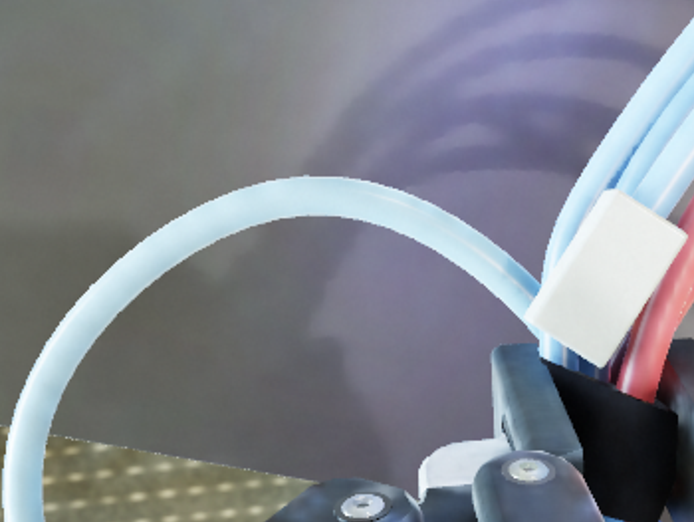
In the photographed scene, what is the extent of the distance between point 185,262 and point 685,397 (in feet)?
0.541

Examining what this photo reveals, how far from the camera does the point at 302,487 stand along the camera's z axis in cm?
99.4

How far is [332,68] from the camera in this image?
285 millimetres

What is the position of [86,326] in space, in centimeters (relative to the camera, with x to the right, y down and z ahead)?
(-3.8, 1.0, 16.9)

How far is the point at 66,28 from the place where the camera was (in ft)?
0.943

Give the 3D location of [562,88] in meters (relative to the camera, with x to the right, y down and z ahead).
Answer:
(0.053, -0.043, 0.282)

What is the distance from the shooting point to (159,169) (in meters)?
0.287

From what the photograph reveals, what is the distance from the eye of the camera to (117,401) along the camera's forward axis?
0.950ft

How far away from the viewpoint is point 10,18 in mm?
288

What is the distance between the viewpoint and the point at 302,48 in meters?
0.285

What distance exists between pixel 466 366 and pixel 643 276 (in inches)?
5.49

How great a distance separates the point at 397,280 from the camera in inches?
11.23

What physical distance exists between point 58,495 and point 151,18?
31.07 inches

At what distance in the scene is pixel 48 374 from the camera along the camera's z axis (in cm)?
16.9

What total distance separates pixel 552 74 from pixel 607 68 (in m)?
0.014

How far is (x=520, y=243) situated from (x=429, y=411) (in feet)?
0.157

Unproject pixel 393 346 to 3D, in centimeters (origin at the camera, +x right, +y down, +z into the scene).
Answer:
(1.2, 2.1, 28.6)

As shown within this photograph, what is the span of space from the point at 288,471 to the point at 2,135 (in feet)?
0.357
